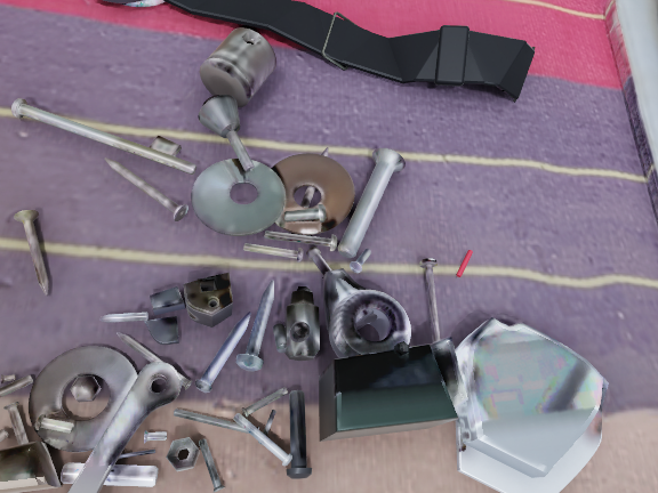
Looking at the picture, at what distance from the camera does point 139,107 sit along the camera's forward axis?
0.17m

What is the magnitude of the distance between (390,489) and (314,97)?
0.425 feet

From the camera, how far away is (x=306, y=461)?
0.432 ft

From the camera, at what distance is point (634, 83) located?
0.706 feet

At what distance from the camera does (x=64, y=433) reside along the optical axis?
12.6 centimetres

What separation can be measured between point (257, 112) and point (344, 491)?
12.2cm

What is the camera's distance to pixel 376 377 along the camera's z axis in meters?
0.13

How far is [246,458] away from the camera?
0.13 meters

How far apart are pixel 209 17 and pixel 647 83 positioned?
6.95 inches

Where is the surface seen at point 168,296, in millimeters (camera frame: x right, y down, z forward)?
(-43, 13, 141)

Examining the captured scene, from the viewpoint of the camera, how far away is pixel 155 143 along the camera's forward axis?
6.48 inches

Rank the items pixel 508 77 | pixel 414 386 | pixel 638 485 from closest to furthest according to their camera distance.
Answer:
1. pixel 414 386
2. pixel 638 485
3. pixel 508 77

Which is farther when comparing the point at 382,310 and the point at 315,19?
the point at 315,19

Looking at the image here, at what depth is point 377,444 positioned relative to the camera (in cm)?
14.1

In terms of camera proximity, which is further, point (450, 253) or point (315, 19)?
point (315, 19)

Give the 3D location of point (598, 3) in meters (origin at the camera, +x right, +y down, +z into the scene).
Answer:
(0.125, -0.113, 0.245)

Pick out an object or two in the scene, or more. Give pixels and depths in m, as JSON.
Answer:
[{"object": "angular metal fitting", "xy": [214, 305], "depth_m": 0.141}, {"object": "short metal cylinder", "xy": [253, 66], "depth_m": 0.168}, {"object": "large grey washer", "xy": [221, 175], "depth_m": 0.164}, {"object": "small spanner", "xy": [88, 477], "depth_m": 0.119}]

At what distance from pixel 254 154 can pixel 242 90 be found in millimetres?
21
